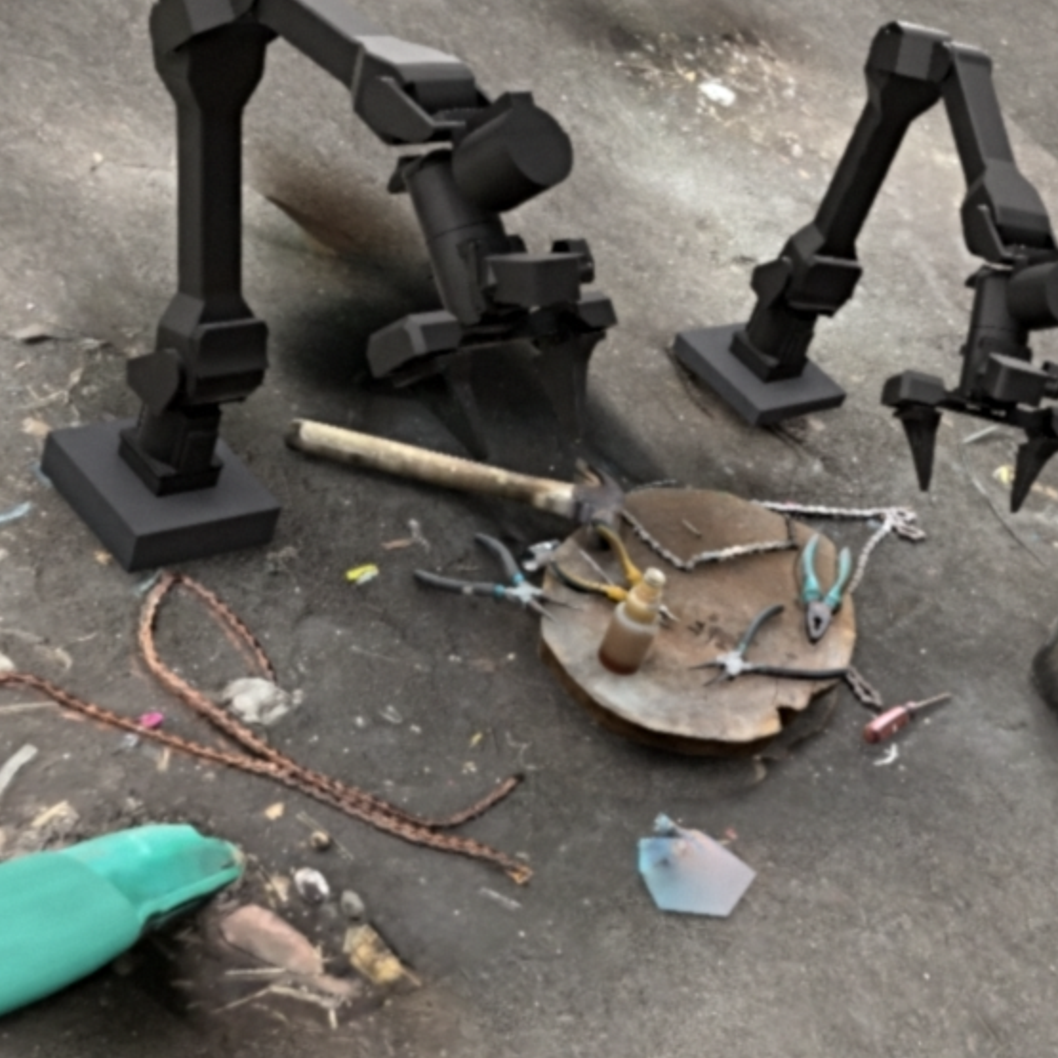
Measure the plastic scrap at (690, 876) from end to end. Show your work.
Real size ~ 9.6 cm
Edge pixels: (640, 840), (733, 907)
Size in pixels = sqrt((733 - 640)**2 + (907 - 840)**2) = 115 px
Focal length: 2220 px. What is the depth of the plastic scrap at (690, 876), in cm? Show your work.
Distance = focal length * real size / size in pixels = 2220 * 9.6 / 115 = 185.3 cm
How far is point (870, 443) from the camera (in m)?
2.423
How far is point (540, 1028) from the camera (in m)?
1.678
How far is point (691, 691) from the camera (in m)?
1.934
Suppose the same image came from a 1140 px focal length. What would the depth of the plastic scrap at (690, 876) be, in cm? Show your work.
Distance = focal length * real size / size in pixels = 1140 * 9.6 / 115 = 95.2 cm
